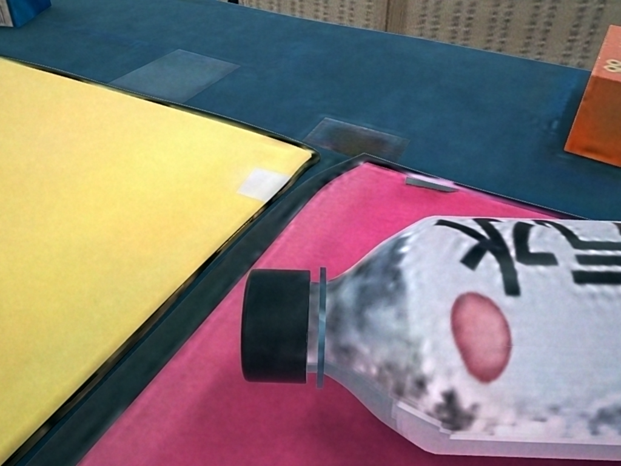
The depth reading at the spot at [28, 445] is 154 millimetres.
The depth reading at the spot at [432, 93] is 348 millimetres.
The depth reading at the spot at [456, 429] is 123 millimetres.
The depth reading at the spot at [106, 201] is 245 millimetres.
